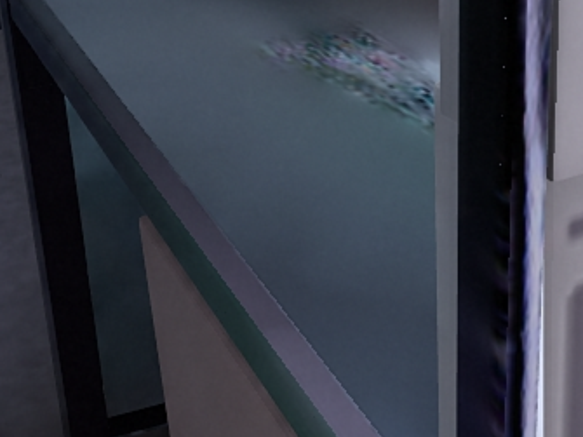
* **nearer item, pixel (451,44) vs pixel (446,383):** pixel (451,44)
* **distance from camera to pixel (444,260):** 0.29 m
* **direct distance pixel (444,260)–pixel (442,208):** 0.01 m
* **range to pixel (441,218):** 0.29 m
